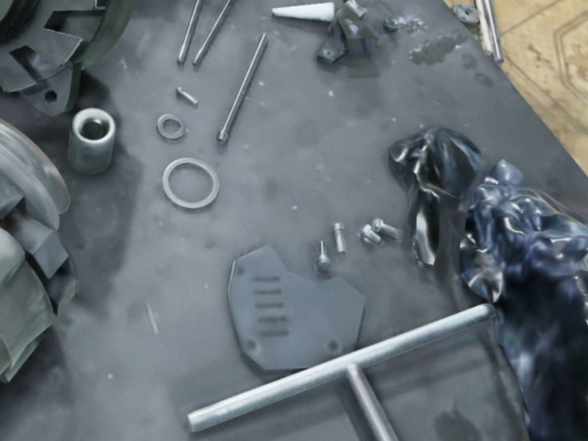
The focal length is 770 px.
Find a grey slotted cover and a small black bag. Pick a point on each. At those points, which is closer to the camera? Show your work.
Grey slotted cover: at (264, 304), depth: about 44.6 cm
Small black bag: at (438, 160), depth: about 51.0 cm
Compare the depths: 44.6 < 51.0
Closer: grey slotted cover
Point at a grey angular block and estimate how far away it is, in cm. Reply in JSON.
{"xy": [343, 39], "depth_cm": 56.3}
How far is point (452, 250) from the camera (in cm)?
49.5
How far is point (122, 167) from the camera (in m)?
0.487
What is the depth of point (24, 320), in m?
0.339
